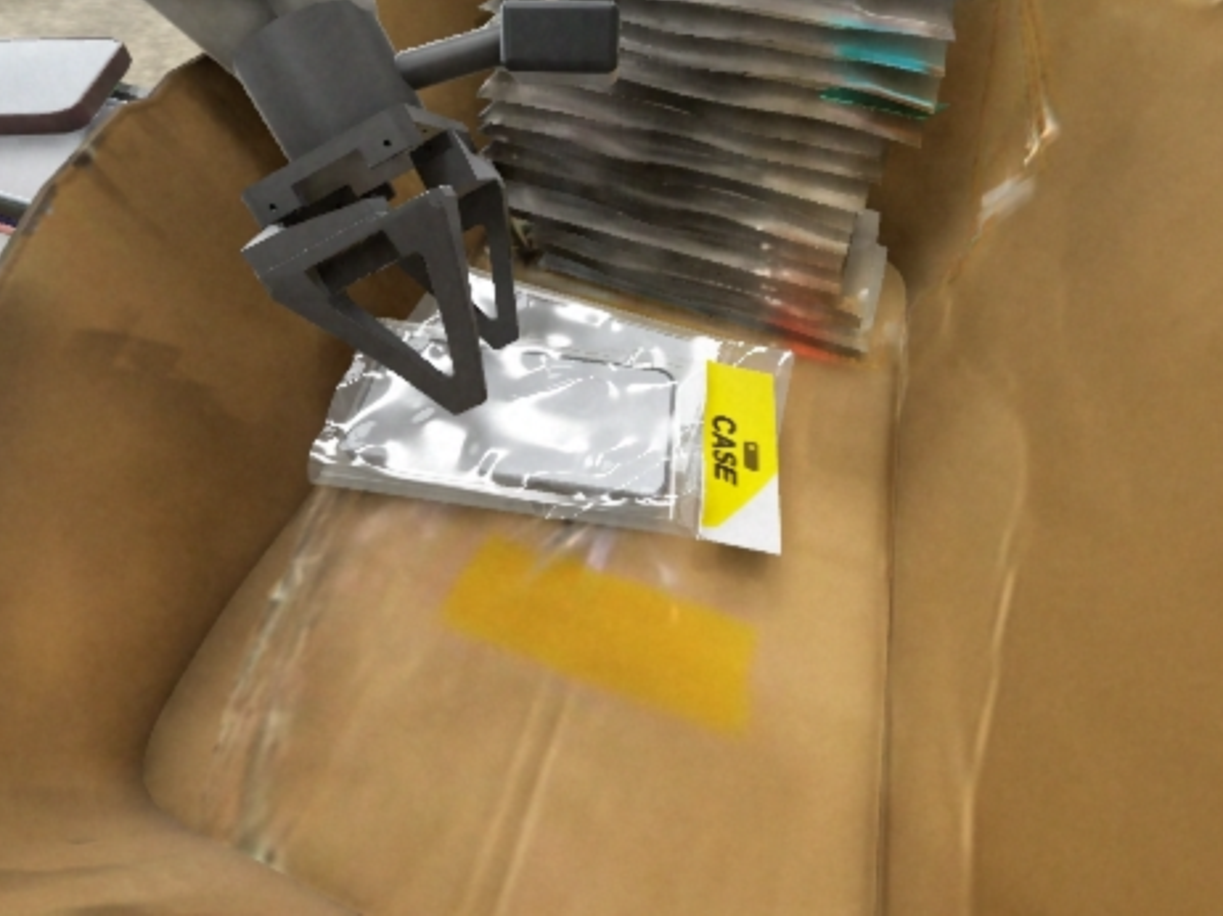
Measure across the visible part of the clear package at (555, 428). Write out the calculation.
True size ≈ 21.5 cm
Opposite edges: (333, 394), (778, 463)
Size in the image = √((778 - 333)² + (463 - 394)²) = 450 px
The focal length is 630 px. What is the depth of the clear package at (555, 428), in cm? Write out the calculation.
Depth = focal length · true size / size in the image = 630 · 21.5 / 450 = 30.1 cm
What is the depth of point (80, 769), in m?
0.207
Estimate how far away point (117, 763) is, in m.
0.228
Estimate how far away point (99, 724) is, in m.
0.219
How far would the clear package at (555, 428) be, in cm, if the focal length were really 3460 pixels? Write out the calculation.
Depth = focal length · true size / size in the image = 3460 · 21.5 / 450 = 165.3 cm
